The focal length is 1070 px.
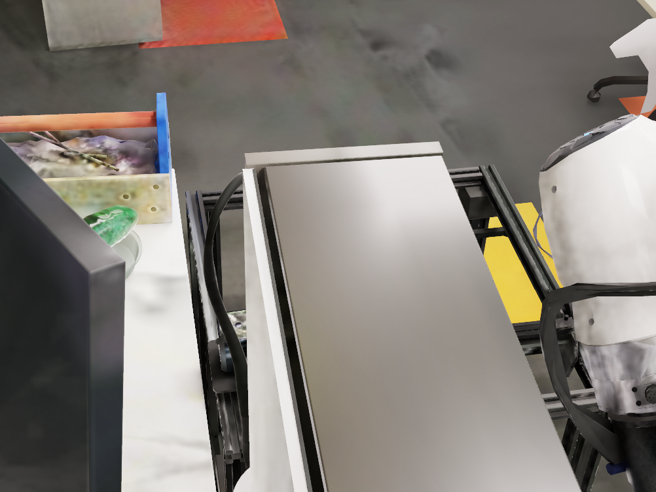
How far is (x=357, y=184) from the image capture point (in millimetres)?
661

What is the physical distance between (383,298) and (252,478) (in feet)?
1.024

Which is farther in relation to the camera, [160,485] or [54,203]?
[160,485]

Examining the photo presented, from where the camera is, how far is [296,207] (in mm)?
641

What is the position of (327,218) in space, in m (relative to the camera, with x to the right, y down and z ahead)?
(0.000, -0.016, 0.634)

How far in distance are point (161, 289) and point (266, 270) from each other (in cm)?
62.1

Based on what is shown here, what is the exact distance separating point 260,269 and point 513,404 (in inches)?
6.39

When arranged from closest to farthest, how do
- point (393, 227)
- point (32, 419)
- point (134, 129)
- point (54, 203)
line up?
point (54, 203)
point (393, 227)
point (32, 419)
point (134, 129)

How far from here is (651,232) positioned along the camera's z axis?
2.141 ft

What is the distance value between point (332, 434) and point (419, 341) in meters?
0.078

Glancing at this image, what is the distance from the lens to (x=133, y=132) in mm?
1333

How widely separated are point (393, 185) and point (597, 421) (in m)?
0.206

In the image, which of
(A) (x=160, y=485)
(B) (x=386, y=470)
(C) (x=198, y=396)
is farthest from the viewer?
(C) (x=198, y=396)

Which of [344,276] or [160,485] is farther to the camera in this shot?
[160,485]

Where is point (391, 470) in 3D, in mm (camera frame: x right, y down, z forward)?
(29, 103, 491)

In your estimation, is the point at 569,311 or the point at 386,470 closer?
the point at 386,470

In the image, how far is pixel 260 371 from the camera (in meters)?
0.645

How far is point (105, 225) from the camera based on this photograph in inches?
47.32

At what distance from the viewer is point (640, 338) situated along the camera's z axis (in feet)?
2.162

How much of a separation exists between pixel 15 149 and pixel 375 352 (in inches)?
33.99

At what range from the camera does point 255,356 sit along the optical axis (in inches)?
26.91

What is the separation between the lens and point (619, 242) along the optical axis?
0.653m

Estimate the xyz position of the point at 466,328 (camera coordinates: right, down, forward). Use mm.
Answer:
(73, 43, 565)
